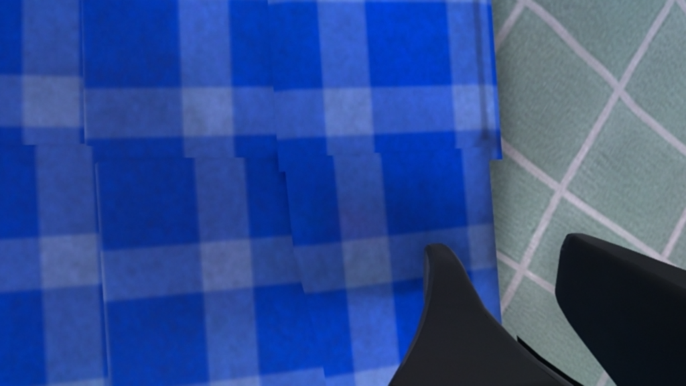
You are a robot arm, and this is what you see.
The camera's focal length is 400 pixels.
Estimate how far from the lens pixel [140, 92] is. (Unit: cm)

11.4 cm.

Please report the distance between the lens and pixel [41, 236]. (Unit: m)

About 0.109 m from the camera.

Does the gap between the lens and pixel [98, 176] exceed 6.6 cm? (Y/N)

Y

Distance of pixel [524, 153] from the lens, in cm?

Looks like 13.8 cm.

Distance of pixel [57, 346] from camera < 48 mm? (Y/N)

N

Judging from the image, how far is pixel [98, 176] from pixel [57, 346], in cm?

It comes to 4.7 cm.

